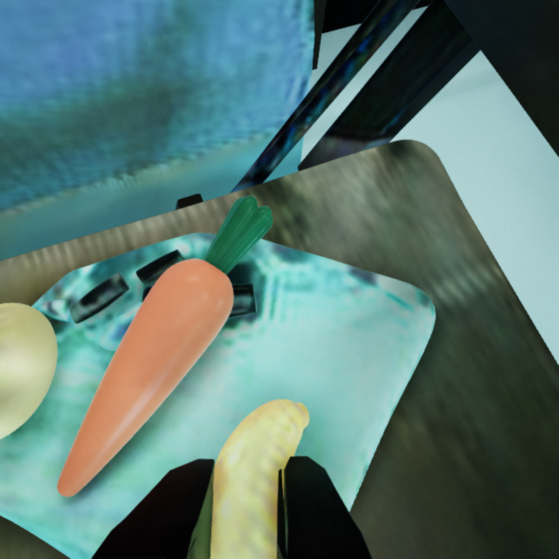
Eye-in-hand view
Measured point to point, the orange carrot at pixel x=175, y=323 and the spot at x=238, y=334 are three centimetres apart.
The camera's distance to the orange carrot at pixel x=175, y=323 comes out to thirteen centimetres.
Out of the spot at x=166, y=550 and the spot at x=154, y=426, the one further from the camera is the spot at x=154, y=426.
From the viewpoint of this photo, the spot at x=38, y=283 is eighteen centimetres away.
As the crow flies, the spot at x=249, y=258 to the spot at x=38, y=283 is ten centimetres.
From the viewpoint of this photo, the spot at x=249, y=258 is sixteen centimetres away.
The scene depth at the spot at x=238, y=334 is sixteen centimetres.
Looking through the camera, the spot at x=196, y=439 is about fifteen centimetres away.
